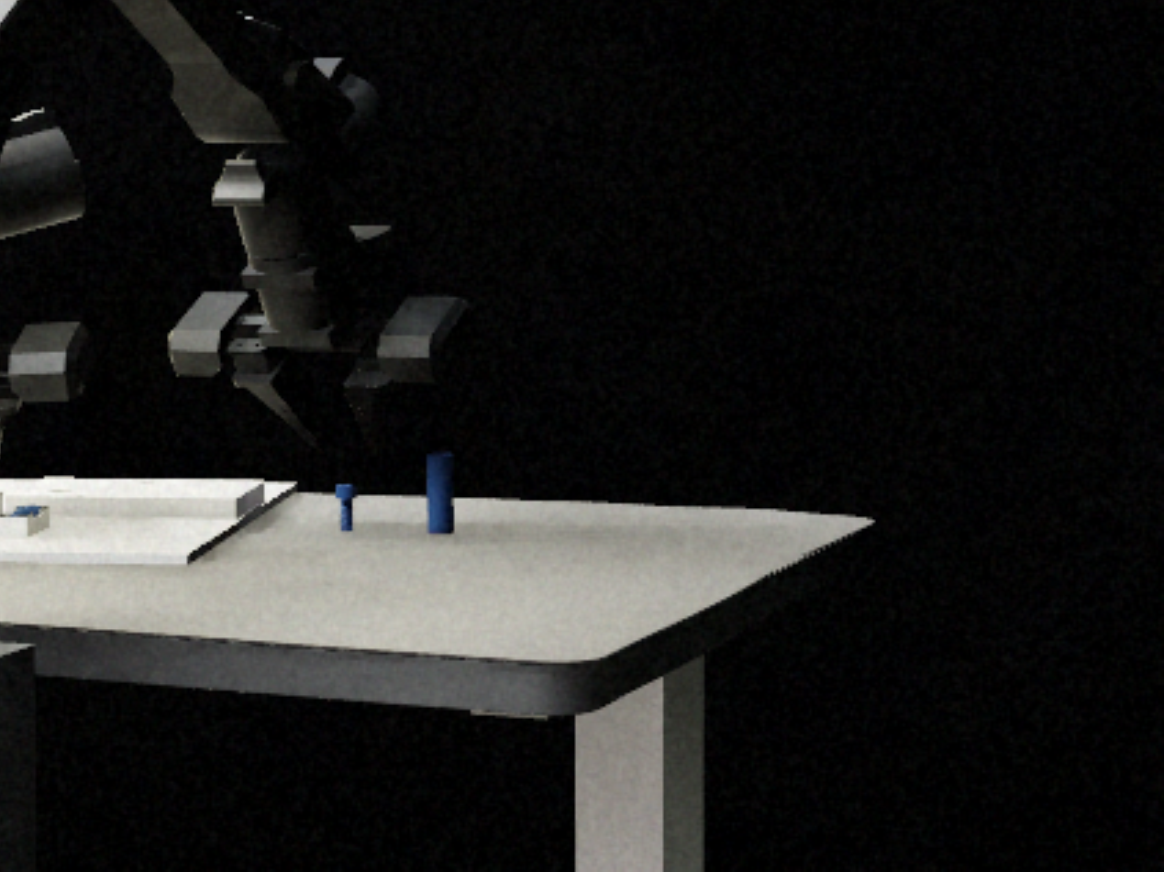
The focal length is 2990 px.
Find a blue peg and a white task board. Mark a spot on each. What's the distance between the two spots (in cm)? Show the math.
Blue peg: pixel (441, 491), depth ~ 183.1 cm
White task board: pixel (149, 537), depth ~ 177.6 cm
Difference across the image ~ 17.8 cm
Depth difference = 183.1 - 177.6 = 5.5 cm
Straight-line distance = sqrt(difference across the image**2 + depth difference**2) = sqrt(17.8**2 + 5.5**2) = 18.6 cm
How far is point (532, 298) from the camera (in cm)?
237.5
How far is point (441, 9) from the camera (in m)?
2.394
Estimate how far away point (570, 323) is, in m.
2.363
